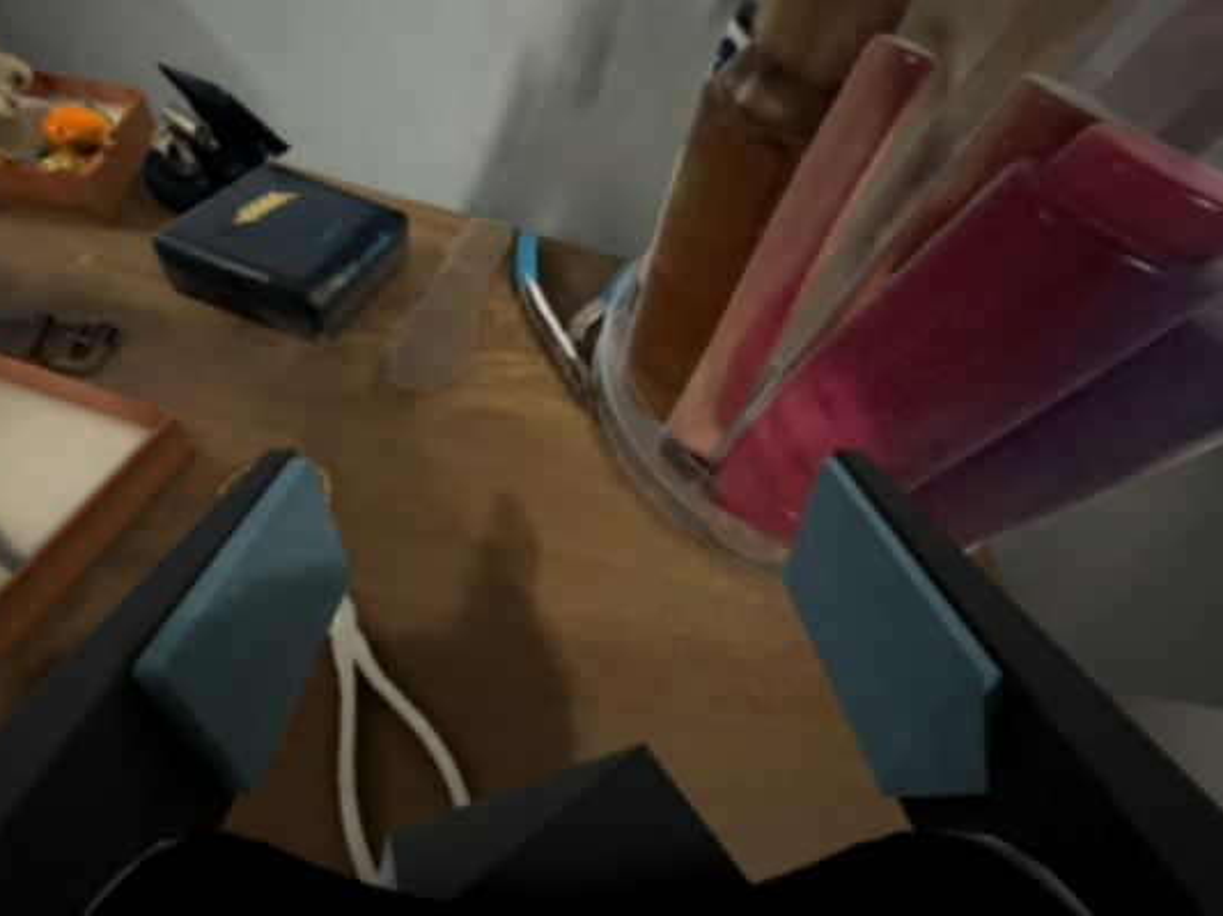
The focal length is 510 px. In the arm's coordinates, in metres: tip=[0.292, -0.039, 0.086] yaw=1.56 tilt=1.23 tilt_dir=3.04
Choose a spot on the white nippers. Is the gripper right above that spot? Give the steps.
White nippers: pixel (345, 623)
Spot straight below the gripper: (483, 669)
Gap right in the image ≈ -0.049 m
Gap up in the image ≈ 0.010 m
Image right, in the arm's axes = (cos(yaw), sin(yaw)) = (cos(1.56), sin(1.56)) = (0.011, 1.000)
Image up, in the arm's axes = (-sin(yaw), cos(yaw)) = (-1.000, 0.011)
Move = gap right * image right + gap up * image up = -0.049 * (0.011, 1.000) + 0.010 * (-1.000, 0.011) = (-0.011, -0.049) m
Goal = tip + move = (0.292, -0.039) + (-0.011, -0.049) = (0.281, -0.088) m
Distance to move = sqrt((-0.011)^2 + (-0.049)^2) = 0.050 m
Lined up (within 0.02 m)? 0.050 >= 0.02, so no
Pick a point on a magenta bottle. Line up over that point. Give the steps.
Magenta bottle: pixel (909, 363)
Spot straight below the gripper: (483, 669)
Gap right in the image ≈ 0.095 m
Gap up in the image ≈ 0.056 m
Image right, in the arm's axes = (cos(yaw), sin(yaw)) = (cos(1.56), sin(1.56)) = (0.011, 1.000)
Image up, in the arm's axes = (-sin(yaw), cos(yaw)) = (-1.000, 0.011)
Move = gap right * image right + gap up * image up = 0.095 * (0.011, 1.000) + 0.056 * (-1.000, 0.011) = (-0.055, 0.096) m
Goal = tip + move = (0.292, -0.039) + (-0.055, 0.096) = (0.237, 0.057) m
Distance to move = sqrt((-0.055)^2 + 0.096^2) = 0.111 m
Lined up before the move (within 0.02 m)? 0.111 >= 0.02, so no
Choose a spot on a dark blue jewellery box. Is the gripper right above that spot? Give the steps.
Dark blue jewellery box: pixel (313, 278)
Spot straight below the gripper: (483, 669)
Gap right in the image ≈ -0.094 m
Gap up in the image ≈ 0.154 m
Image right, in the arm's axes = (cos(yaw), sin(yaw)) = (cos(1.56), sin(1.56)) = (0.011, 1.000)
Image up, in the arm's axes = (-sin(yaw), cos(yaw)) = (-1.000, 0.011)
Move = gap right * image right + gap up * image up = -0.094 * (0.011, 1.000) + 0.154 * (-1.000, 0.011) = (-0.155, -0.092) m
Goal = tip + move = (0.292, -0.039) + (-0.155, -0.092) = (0.137, -0.131) m
Distance to move = sqrt((-0.155)^2 + (-0.092)^2) = 0.180 m
Lined up (within 0.02 m)? 0.180 >= 0.02, so no
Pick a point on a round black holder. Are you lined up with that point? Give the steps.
Round black holder: pixel (203, 177)
Spot straight below the gripper: (483, 669)
Gap right in the image ≈ -0.171 m
Gap up in the image ≈ 0.233 m
Image right, in the arm's axes = (cos(yaw), sin(yaw)) = (cos(1.56), sin(1.56)) = (0.011, 1.000)
Image up, in the arm's axes = (-sin(yaw), cos(yaw)) = (-1.000, 0.011)
Move = gap right * image right + gap up * image up = -0.171 * (0.011, 1.000) + 0.233 * (-1.000, 0.011) = (-0.235, -0.168) m
Goal = tip + move = (0.292, -0.039) + (-0.235, -0.168) = (0.057, -0.207) m
Distance to move = sqrt((-0.235)^2 + (-0.168)^2) = 0.289 m
Lined up (within 0.02 m)? 0.289 >= 0.02, so no
